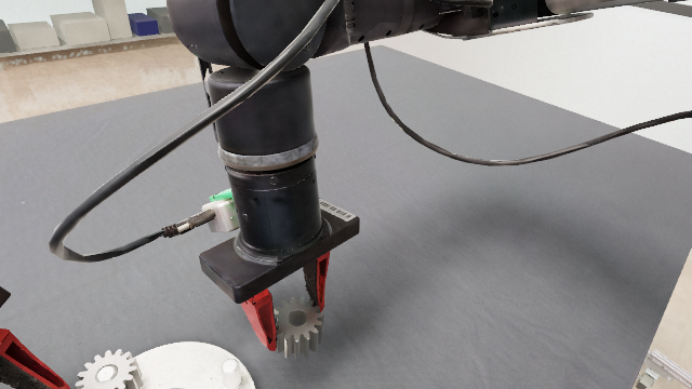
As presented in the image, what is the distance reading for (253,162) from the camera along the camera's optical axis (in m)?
0.23

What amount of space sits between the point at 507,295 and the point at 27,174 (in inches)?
25.75

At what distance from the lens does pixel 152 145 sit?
2.140ft

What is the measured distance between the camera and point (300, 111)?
22.6 centimetres

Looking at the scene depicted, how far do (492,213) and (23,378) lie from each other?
538mm

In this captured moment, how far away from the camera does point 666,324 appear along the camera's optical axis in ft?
5.24

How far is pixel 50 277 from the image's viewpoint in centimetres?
42.1

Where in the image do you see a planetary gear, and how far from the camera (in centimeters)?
[297,333], 30.8 centimeters

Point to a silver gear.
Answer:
(129,369)

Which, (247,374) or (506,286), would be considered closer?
(247,374)

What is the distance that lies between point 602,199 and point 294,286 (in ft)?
1.69

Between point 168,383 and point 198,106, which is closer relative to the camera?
point 168,383

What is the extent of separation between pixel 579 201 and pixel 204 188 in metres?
0.57

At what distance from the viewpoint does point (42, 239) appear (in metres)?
0.46

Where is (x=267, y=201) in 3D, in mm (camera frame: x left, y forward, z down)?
(47, 240, 4)

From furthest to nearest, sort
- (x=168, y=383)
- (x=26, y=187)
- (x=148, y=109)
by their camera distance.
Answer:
(x=148, y=109)
(x=26, y=187)
(x=168, y=383)

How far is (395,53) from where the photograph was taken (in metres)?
1.19

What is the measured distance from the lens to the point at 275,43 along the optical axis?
0.650 feet

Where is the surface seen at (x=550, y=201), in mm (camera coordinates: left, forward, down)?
(-318, 621, 11)
